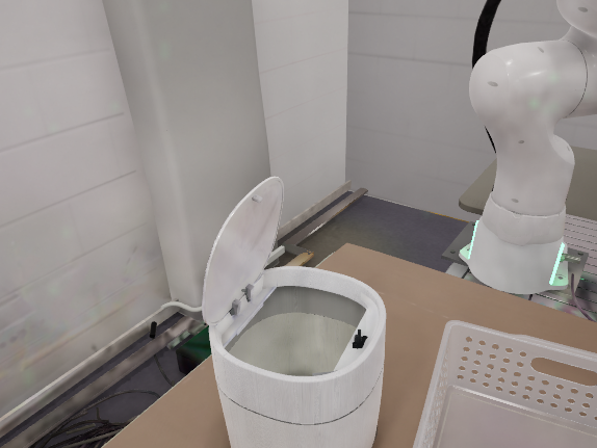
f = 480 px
1. Which would the camera see as farther away: the spot at pixel (1, 136) or the white trash bin @ (285, 381)?
Depth comparison of the spot at pixel (1, 136) and the white trash bin @ (285, 381): the farther is the spot at pixel (1, 136).
2. How far apart are the spot at pixel (53, 332) and the spot at pixel (180, 145) in real space, point to point?
The 3D distance between the spot at pixel (53, 332) and the spot at pixel (180, 145) comes to 0.74 meters.
3. Which is farther out, the spot at pixel (241, 229) or the spot at pixel (73, 369)?
Of the spot at pixel (241, 229) and the spot at pixel (73, 369), the one with the larger depth is the spot at pixel (73, 369).
4. Please determine how far apart the white trash bin @ (285, 381) and the spot at pixel (56, 133) are.
From the white trash bin @ (285, 381) to the spot at pixel (56, 133) it is 1.36 meters.
5. The spot at pixel (525, 155) further away than the spot at pixel (180, 145)?
nope
